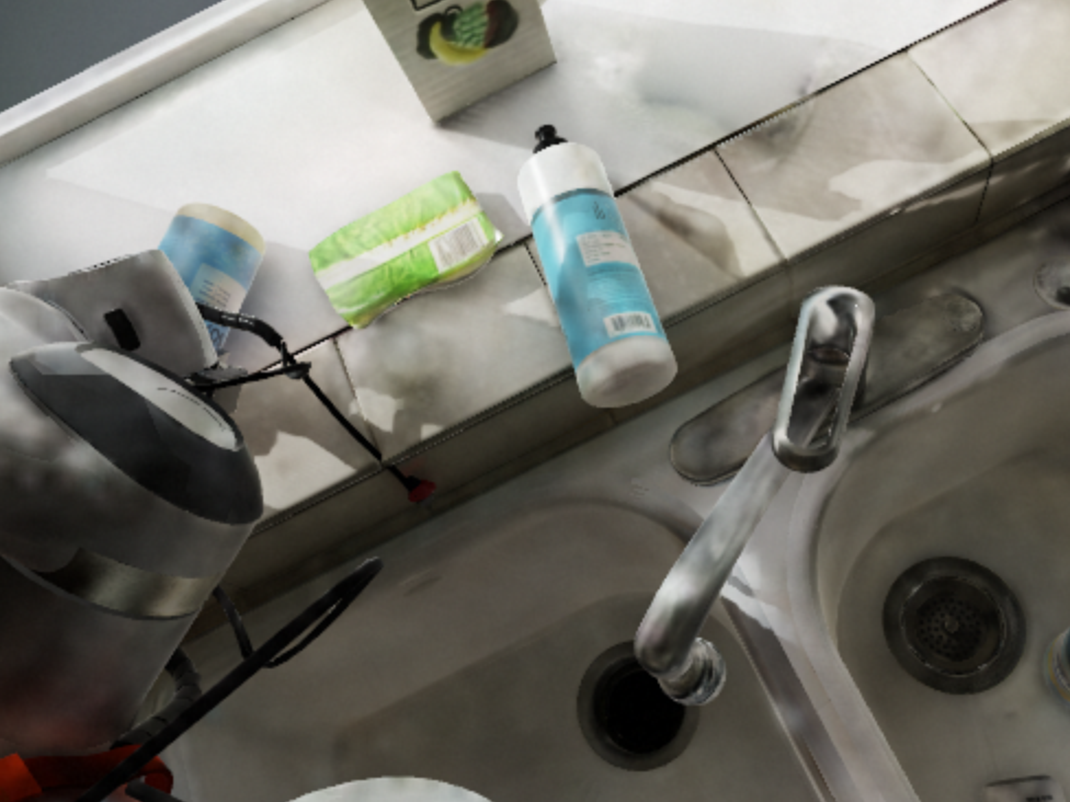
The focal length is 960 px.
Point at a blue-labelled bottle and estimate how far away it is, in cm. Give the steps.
Location: (590, 272)
Opposite edges: (551, 147), (636, 402)
Size in pixels = sqrt((636 - 551)^2 + (402 - 147)^2) = 269 px
Real size ≈ 18.2 cm
Distance from the camera = focal length * real size / size in pixels = 960 * 18.2 / 269 = 65.0 cm
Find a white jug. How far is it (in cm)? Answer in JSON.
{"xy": [490, 3], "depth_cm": 67.5}
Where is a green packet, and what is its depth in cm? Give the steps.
Location: (367, 261)
Opposite edges: (326, 294), (484, 211)
Size in pixels = sqrt((484 - 326)^2 + (294 - 211)^2) = 178 px
Real size ≈ 12.9 cm
Distance from the camera = focal length * real size / size in pixels = 960 * 12.9 / 178 = 69.6 cm
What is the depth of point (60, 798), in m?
0.349
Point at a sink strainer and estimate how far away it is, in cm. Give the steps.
Location: (972, 629)
Opposite edges: (919, 659), (986, 591)
Size in pixels = sqrt((986 - 919)^2 + (659 - 591)^2) = 95 px
Real size ≈ 8.3 cm
Distance from the camera = focal length * real size / size in pixels = 960 * 8.3 / 95 = 83.9 cm
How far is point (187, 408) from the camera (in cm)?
40.3
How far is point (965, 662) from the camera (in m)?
0.818
